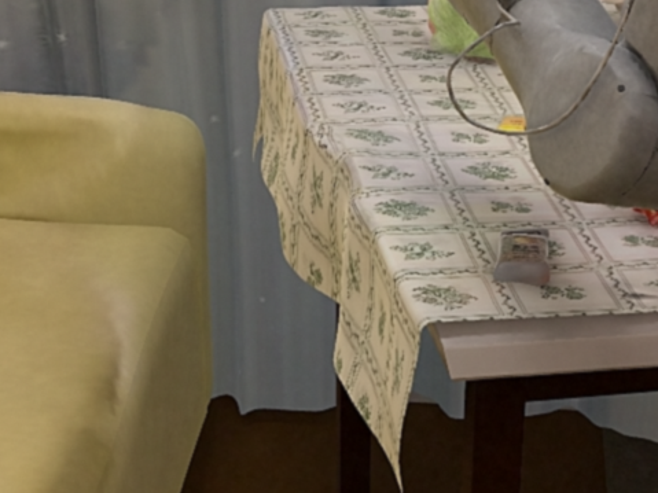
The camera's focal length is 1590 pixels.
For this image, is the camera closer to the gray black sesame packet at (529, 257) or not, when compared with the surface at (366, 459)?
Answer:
yep
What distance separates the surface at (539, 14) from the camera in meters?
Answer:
1.06 m
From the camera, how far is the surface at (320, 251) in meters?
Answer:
1.66 m
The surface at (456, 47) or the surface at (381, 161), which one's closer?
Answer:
the surface at (381, 161)
